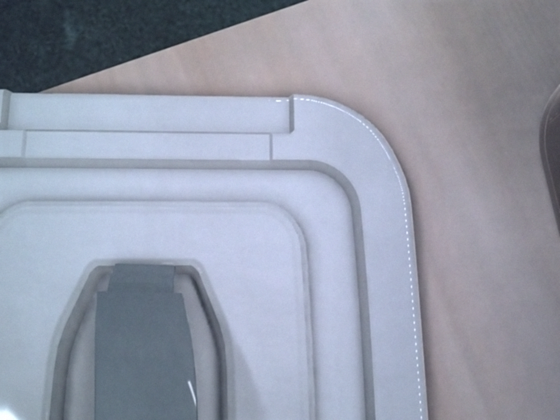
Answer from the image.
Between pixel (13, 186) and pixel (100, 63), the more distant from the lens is pixel (100, 63).
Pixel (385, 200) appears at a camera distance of 19.1 cm.
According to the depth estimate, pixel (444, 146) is 21.0 cm from the camera.
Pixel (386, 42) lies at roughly 21.7 cm from the camera.
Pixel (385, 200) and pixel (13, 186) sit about 11.8 cm from each other.
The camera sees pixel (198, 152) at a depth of 19.1 cm.
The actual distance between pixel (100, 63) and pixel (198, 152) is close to 71.6 cm.
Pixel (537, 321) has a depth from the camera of 19.9 cm.
